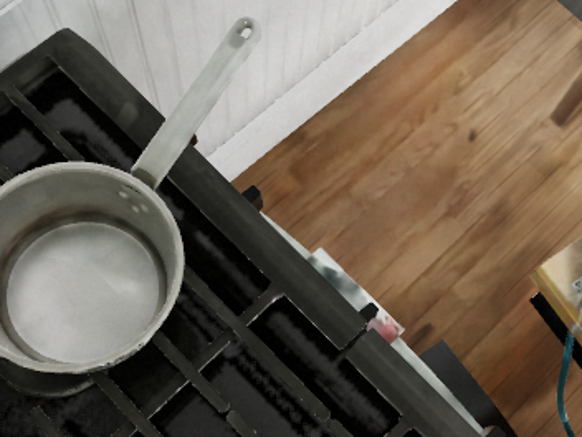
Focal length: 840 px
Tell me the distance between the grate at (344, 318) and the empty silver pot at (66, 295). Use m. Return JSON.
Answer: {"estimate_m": 0.218}
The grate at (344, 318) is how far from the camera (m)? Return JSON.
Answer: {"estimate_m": 0.671}
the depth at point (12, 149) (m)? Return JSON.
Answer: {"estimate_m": 0.742}
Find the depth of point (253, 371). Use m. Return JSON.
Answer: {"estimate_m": 0.714}
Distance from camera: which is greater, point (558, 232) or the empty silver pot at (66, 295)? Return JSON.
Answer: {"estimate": "point (558, 232)"}
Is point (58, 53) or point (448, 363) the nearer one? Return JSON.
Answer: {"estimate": "point (58, 53)"}
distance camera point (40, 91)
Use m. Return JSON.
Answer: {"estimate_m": 0.761}
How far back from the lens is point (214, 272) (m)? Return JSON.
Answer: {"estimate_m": 0.720}
